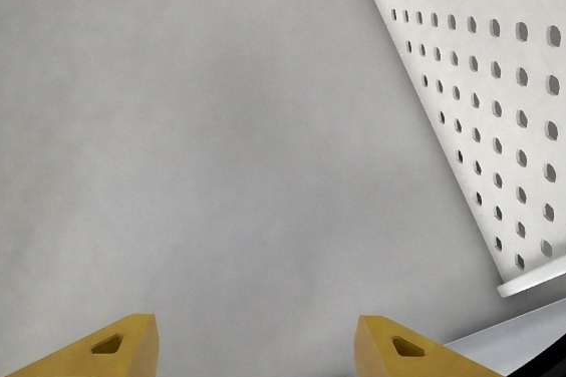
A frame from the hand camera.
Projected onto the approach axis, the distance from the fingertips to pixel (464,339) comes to 71 mm.
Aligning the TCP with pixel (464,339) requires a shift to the right.
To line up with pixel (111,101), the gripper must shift left.
